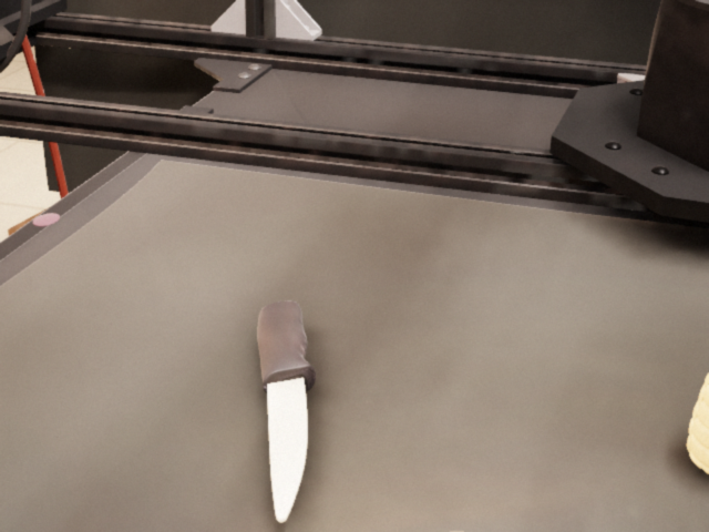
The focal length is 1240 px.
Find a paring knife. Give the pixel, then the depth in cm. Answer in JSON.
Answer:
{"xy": [278, 339], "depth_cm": 45.4}

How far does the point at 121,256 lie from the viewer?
21.75 inches

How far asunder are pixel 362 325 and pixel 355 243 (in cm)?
7.9

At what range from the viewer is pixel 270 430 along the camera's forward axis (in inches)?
16.14

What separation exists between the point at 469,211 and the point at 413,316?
113 mm

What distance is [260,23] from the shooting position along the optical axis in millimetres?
814

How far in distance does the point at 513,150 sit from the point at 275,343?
221mm

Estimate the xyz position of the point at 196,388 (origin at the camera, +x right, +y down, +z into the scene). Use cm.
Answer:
(-5.7, 4.4, 44.9)

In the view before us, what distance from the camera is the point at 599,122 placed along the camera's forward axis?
2.057 ft

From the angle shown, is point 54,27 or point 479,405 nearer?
point 479,405

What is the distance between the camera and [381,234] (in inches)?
22.64

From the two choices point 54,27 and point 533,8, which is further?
point 54,27

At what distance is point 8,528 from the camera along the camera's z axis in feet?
1.23

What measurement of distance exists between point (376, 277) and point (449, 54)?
0.28 metres

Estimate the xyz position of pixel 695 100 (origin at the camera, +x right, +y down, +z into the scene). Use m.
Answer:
(0.155, -0.076, 0.568)

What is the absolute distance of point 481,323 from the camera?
497 mm

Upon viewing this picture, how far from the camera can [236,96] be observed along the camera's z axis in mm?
765

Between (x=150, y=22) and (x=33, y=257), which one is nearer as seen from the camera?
(x=33, y=257)
